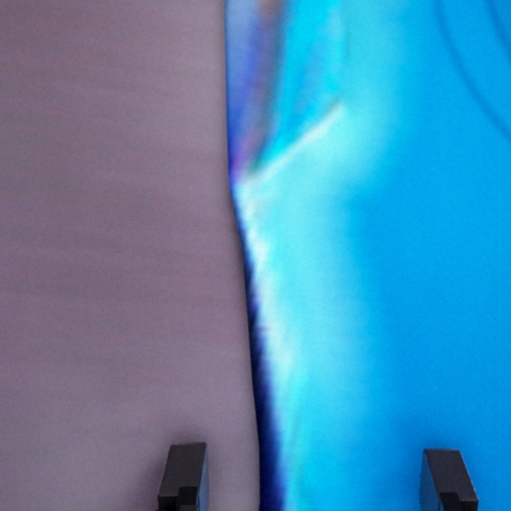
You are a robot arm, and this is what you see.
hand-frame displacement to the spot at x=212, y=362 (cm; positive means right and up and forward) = [-2.5, 1.7, 2.2]
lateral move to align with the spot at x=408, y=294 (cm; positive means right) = 2.5
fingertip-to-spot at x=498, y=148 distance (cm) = 9.5
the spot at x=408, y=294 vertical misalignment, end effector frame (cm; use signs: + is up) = 3.2
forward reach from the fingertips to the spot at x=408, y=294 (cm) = 2.9
